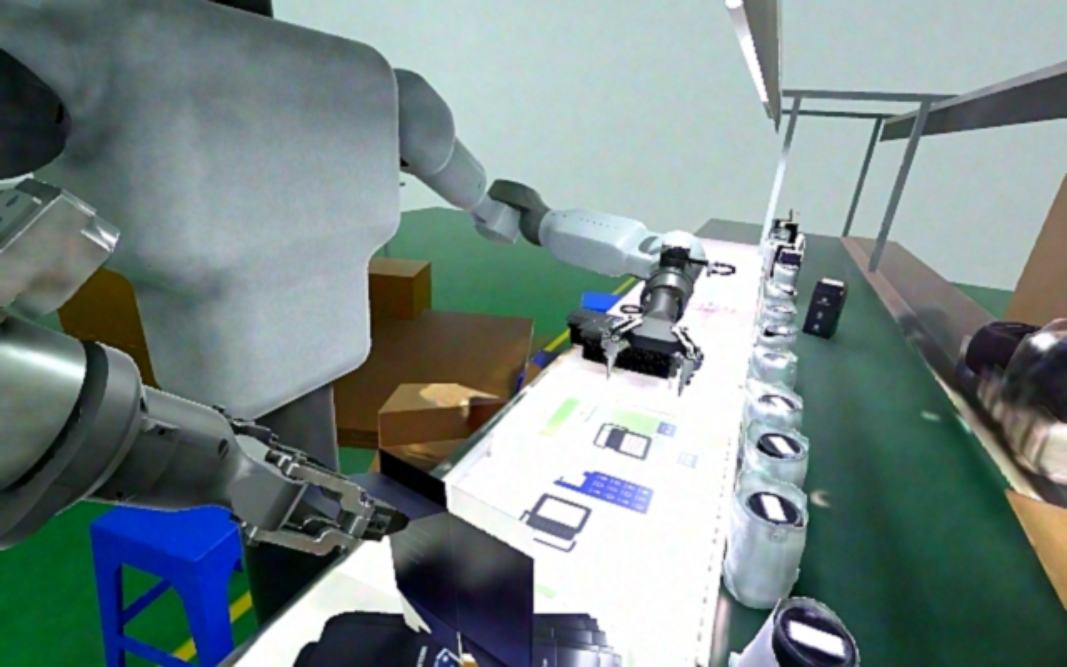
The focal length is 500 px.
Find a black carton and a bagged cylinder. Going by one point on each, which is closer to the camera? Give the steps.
Black carton: pixel (485, 594), depth ≈ 38.5 cm
Bagged cylinder: pixel (761, 549), depth ≈ 57.4 cm
Comparison: 38.5 < 57.4
Closer: black carton
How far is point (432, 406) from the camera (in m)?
1.426
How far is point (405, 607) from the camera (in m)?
0.480
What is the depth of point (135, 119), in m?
0.360
